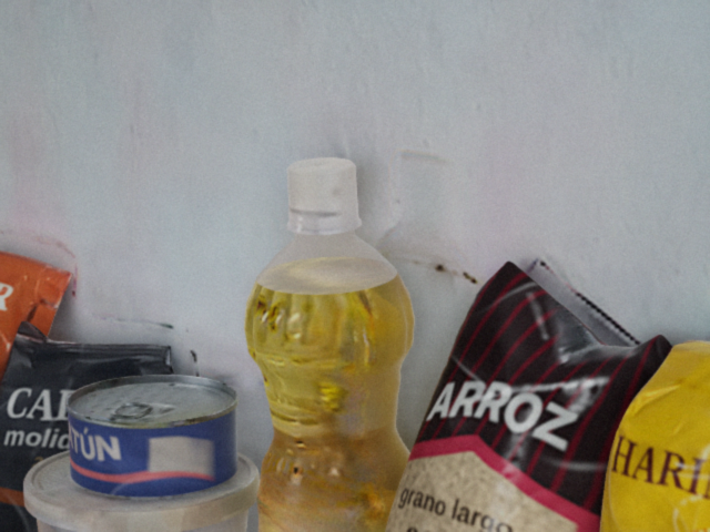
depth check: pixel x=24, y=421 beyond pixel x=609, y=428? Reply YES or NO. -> YES
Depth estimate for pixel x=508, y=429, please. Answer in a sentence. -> It's about 89.8 cm away.
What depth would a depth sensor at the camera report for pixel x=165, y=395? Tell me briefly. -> 104.9 cm or so.
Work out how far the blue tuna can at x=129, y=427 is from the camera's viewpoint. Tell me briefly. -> About 98.9 cm from the camera.
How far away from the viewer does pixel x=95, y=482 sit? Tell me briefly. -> About 100.5 cm from the camera.
